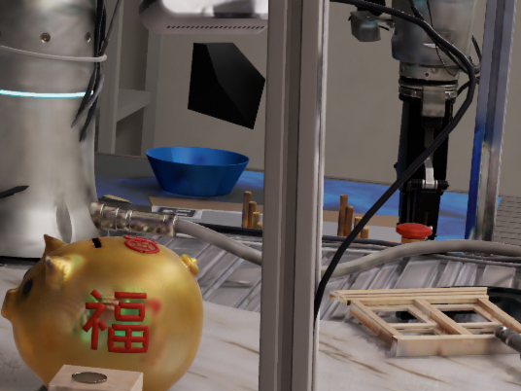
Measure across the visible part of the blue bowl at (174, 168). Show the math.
Physical span ≈ 12.6 cm
Edge pixels: (153, 171), (242, 171)
Span in the image = 242 − 153 = 89 px
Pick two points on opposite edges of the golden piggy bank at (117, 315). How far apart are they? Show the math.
Physical span ≈ 15.7 cm
Edge pixels: (3, 301), (203, 326)
Span in the image = √((203 − 3)² + (326 − 301)²) = 202 px
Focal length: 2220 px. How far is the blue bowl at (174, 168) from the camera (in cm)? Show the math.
Distance = focal length × physical span / span in the image = 2220 × 12.6 / 89 = 314.3 cm
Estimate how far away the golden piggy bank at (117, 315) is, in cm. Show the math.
Distance = focal length × physical span / span in the image = 2220 × 15.7 / 202 = 172.5 cm
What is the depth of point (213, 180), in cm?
312.6
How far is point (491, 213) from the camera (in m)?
2.390
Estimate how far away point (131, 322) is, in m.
1.698
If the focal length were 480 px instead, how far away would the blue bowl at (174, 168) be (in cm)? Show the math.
Distance = focal length × physical span / span in the image = 480 × 12.6 / 89 = 68.0 cm
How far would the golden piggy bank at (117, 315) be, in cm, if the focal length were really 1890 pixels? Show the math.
Distance = focal length × physical span / span in the image = 1890 × 15.7 / 202 = 146.9 cm
